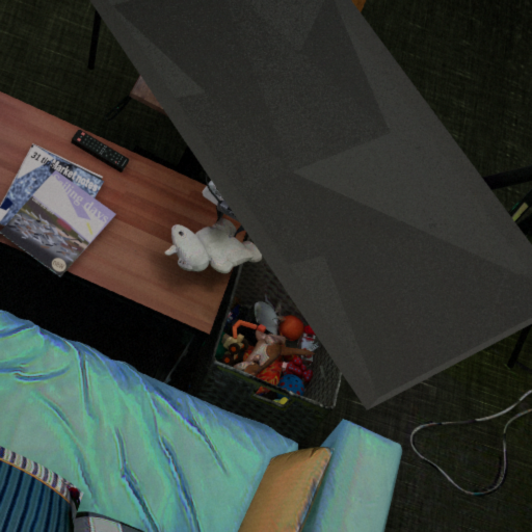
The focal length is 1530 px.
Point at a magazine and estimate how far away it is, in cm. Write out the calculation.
Location: (74, 219)
Opposite edges: (29, 198), (85, 248)
Size in the image = √((85 − 29)² + (248 − 198)²) = 75 px
Actual size ≈ 19.8 cm
Depth = focal length × actual size / size in the image = 1530 × 19.8 / 75 = 403.9 cm
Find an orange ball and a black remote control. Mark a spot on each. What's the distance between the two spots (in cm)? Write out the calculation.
Orange ball: at (290, 329), depth ≈ 456.9 cm
Black remote control: at (112, 155), depth ≈ 416.1 cm
Difference across the image ≈ 69.4 cm
Depth difference = 456.9 − 416.1 = 40.8 cm
Total distance = √(difference across the image² + depth difference²) = √(69.4² + 40.8²) = 80.5 cm
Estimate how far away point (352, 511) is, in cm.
363.5
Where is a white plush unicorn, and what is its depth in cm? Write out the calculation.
Location: (190, 247)
Opposite edges: (209, 226), (215, 270)
Size in the image = √((215 − 209)² + (270 − 226)²) = 44 px
Actual size ≈ 11.6 cm
Depth = focal length × actual size / size in the image = 1530 × 11.6 / 44 = 403.4 cm
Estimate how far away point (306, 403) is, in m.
4.128
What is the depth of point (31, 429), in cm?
371.7
